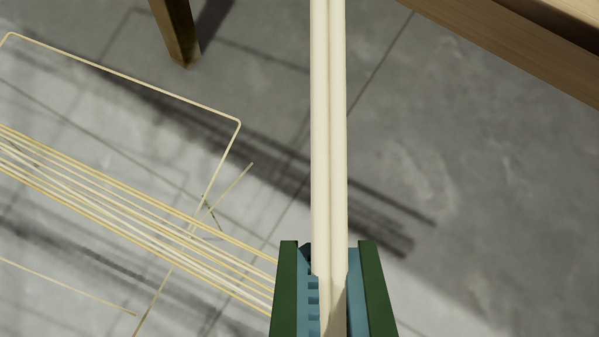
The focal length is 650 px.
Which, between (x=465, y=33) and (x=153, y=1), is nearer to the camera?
(x=465, y=33)

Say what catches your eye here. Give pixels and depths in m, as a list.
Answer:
- thin pale wooden stick [319, 87]: 0.128 m

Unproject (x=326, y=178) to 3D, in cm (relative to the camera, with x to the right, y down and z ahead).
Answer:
(0.5, 0.2, 12.5)

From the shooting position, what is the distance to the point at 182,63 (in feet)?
2.749

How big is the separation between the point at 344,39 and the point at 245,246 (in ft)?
1.512

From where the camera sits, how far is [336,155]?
127 mm

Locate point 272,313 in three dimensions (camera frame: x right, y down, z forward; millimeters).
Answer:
(-5, 25, 114)

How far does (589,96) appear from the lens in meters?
0.436

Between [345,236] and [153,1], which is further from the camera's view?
[153,1]

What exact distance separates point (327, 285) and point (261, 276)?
1.508 feet

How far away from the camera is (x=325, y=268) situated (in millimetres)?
122

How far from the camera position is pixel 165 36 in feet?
2.608

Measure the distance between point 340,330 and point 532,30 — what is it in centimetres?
34.6

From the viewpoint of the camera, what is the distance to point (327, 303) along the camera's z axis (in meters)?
0.122

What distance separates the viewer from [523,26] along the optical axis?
416 mm

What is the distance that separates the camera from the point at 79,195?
594 mm

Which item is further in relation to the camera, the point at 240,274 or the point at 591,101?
the point at 240,274
